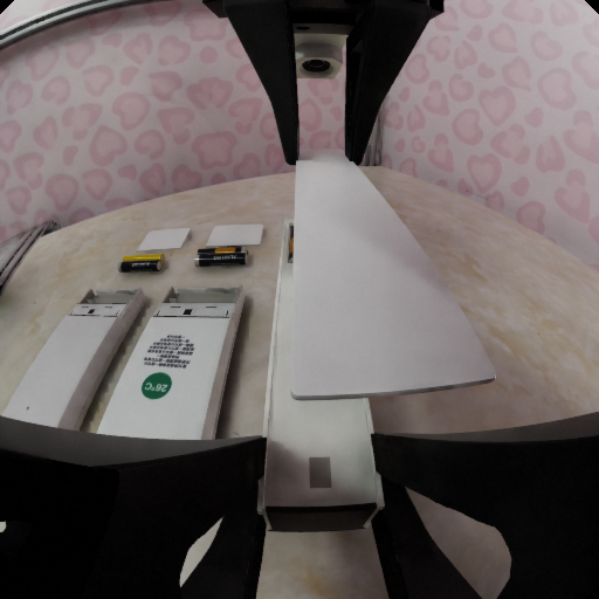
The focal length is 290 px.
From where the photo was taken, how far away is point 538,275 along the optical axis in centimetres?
22.3

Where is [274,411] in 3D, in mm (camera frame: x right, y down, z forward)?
(-7, 30, 71)

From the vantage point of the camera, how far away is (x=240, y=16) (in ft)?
0.201

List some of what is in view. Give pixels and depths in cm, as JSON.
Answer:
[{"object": "dark battery", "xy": [139, 264], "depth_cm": 21.9}, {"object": "white remote control", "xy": [68, 399], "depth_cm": 10.5}]

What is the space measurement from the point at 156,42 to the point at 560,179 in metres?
0.708

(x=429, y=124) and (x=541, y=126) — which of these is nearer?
(x=541, y=126)

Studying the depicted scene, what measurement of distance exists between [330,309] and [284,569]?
10.2cm

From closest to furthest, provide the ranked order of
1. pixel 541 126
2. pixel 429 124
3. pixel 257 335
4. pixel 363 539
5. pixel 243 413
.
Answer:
pixel 363 539 → pixel 243 413 → pixel 257 335 → pixel 541 126 → pixel 429 124

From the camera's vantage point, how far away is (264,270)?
225mm

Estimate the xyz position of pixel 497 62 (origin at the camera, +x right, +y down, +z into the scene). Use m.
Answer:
(0.336, -0.402, 0.278)

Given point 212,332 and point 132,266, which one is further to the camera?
point 132,266

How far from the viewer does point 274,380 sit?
3.12 inches

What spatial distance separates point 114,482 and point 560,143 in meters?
0.536

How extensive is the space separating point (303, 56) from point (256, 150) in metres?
0.422

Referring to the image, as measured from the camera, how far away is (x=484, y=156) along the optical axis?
1.280ft

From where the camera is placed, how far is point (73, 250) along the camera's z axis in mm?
273

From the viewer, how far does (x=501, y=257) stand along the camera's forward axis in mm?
248

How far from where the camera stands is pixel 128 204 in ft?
1.507
